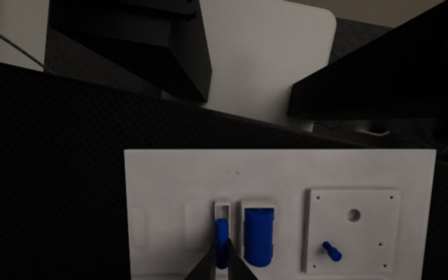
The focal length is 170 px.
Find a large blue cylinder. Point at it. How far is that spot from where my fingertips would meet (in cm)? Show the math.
Where the fingertips would meet: pixel (222, 243), depth ≈ 19.0 cm
Large blue cylinder: pixel (258, 241), depth ≈ 18.9 cm
Ahead = object depth - fingertip depth = 18.9 - 19.0 = -0.1 cm
Right of the fingertips ≈ 3.9 cm
Down from the fingertips ≈ -0.3 cm
Straight-line distance = √(ahead² + right² + down²) = √((-0.1)² + 3.9² + (-0.3)²) = 3.9 cm
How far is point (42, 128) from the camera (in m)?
0.214
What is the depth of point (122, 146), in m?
0.218
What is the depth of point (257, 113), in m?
0.784
